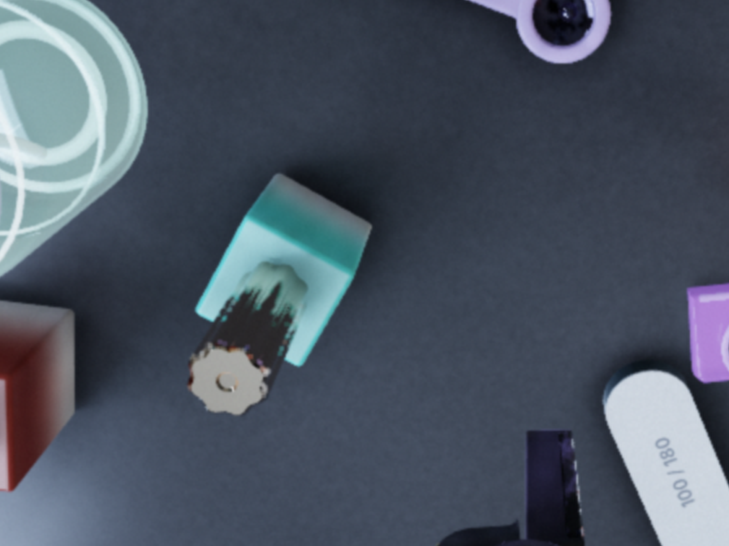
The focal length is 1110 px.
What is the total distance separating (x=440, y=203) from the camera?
0.274 metres

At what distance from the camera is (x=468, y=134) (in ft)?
0.877

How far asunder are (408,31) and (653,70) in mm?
58

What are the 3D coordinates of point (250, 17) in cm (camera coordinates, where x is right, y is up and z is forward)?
(-2.6, 5.9, 26.4)

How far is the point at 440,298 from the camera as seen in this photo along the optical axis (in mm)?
283

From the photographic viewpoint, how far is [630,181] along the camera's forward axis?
267 mm

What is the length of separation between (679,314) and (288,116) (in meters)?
0.109

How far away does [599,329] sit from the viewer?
11.04 inches

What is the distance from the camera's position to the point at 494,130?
10.49 inches

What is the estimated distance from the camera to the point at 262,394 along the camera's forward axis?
0.205m

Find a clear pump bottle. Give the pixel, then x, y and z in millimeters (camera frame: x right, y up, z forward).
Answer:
(5, 82), at (-62, 33, 205)

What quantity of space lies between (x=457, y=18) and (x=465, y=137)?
28 millimetres

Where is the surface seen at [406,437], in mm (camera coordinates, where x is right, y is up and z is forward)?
(12, -44, 297)

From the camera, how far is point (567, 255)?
275mm
